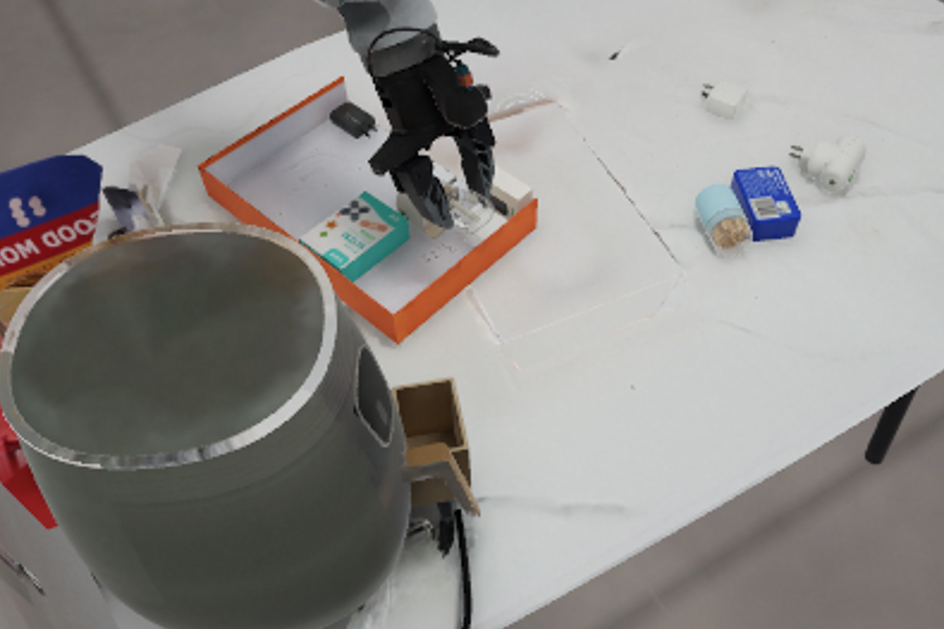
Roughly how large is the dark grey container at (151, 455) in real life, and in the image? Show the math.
Physical size ≈ 32.2 cm
Opposite edges: (95, 244), (366, 599)
Apparent size = √((366 − 95)² + (599 − 244)²) = 447 px
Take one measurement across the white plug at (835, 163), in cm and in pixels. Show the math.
Physical size ≈ 6.8 cm
Opposite edges: (805, 170), (865, 158)
Apparent size = √((865 − 805)² + (170 − 158)²) = 61 px
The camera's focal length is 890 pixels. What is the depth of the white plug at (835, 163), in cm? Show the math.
Distance = focal length × physical size ÷ apparent size = 890 × 6.8 ÷ 61 = 99.2 cm
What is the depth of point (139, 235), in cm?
60.1
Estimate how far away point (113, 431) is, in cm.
51.7
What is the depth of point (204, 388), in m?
0.534
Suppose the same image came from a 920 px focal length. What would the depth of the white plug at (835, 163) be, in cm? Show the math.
Distance = focal length × physical size ÷ apparent size = 920 × 6.8 ÷ 61 = 102.6 cm
